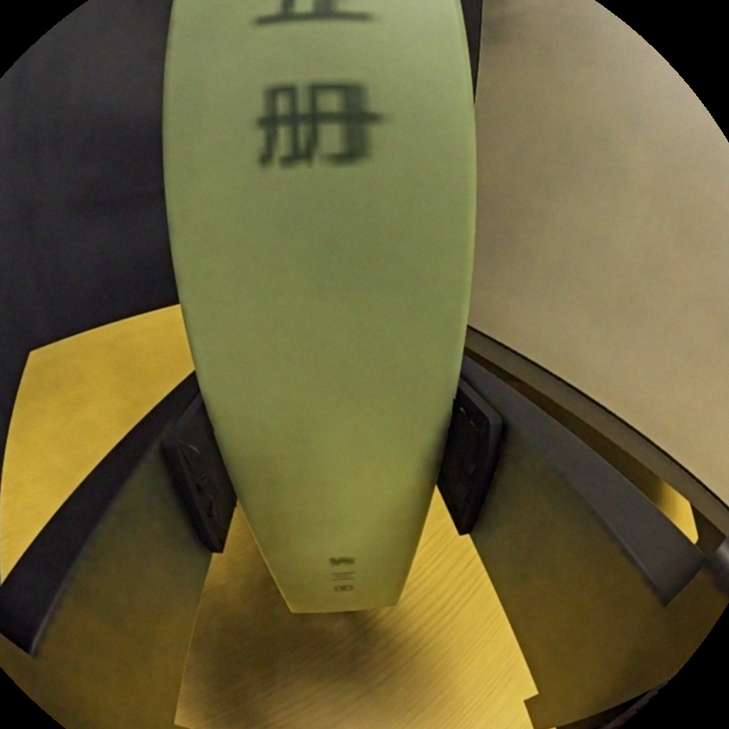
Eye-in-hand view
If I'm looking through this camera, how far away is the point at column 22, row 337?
594 millimetres

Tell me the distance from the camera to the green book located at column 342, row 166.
31 millimetres

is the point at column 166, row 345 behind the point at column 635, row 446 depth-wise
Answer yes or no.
yes

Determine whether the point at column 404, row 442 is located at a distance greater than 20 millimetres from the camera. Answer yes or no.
yes

